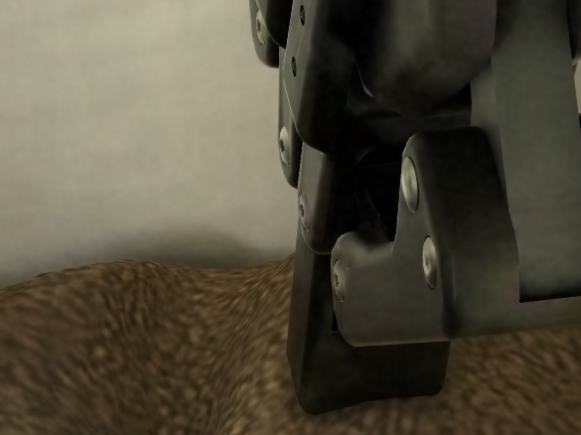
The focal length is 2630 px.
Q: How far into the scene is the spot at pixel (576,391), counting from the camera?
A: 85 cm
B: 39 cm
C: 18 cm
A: B: 39 cm
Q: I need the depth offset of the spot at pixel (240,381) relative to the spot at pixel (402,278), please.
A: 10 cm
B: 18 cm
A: A: 10 cm
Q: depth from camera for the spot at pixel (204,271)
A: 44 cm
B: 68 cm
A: A: 44 cm
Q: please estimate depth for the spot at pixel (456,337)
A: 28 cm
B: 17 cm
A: A: 28 cm
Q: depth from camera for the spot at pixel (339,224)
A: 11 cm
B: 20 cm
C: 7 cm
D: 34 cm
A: D: 34 cm
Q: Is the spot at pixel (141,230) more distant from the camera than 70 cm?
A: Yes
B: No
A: B: No
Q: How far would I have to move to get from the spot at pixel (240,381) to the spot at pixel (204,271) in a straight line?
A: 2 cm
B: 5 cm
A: B: 5 cm
